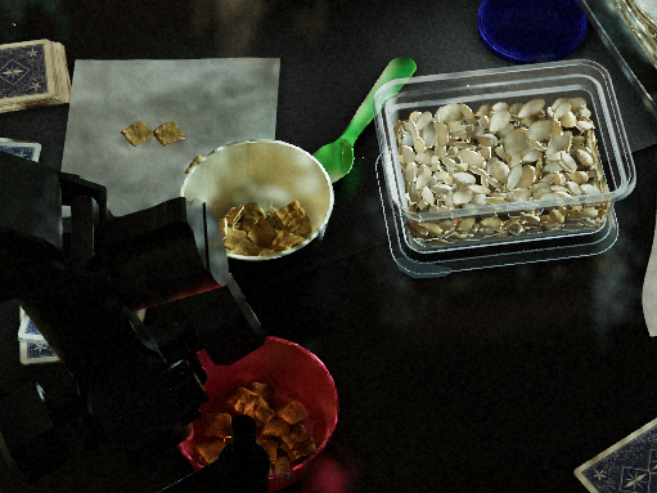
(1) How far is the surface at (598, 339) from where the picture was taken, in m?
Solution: 1.63 metres
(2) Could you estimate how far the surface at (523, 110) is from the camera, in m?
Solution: 1.70 metres
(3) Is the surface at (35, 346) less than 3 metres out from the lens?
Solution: yes
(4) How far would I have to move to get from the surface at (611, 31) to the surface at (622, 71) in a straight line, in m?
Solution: 0.04 metres
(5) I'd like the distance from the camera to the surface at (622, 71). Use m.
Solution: 1.75 metres
